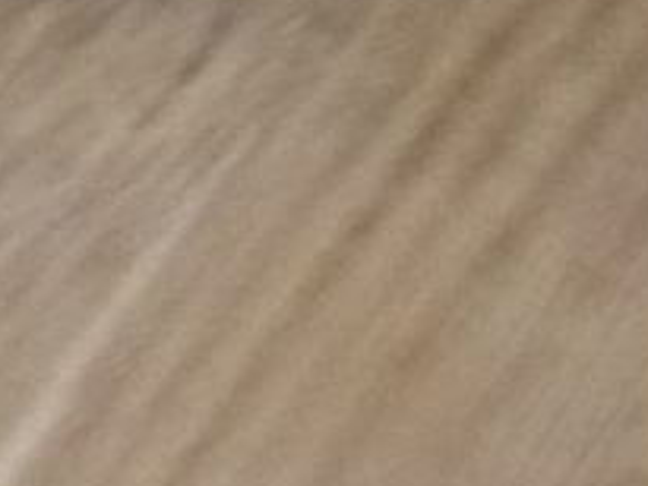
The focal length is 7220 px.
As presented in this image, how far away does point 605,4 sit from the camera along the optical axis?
84.4cm

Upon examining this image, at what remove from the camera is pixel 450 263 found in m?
0.805

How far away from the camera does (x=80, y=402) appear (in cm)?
78.1

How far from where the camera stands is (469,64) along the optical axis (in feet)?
2.734

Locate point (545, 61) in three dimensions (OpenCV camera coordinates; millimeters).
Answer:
(26, -21, 835)

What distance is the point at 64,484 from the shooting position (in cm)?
77.0

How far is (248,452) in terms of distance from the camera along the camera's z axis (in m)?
0.777

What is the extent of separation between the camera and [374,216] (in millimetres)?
810

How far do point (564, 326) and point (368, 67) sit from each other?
4.9 cm

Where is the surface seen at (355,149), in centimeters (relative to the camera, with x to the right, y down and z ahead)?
(0.4, -1.1, 81.9)

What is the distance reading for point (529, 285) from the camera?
803mm

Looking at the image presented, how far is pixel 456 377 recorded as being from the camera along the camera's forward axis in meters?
0.790

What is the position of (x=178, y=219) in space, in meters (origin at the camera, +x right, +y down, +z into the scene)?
(-0.016, -0.003, 0.807)
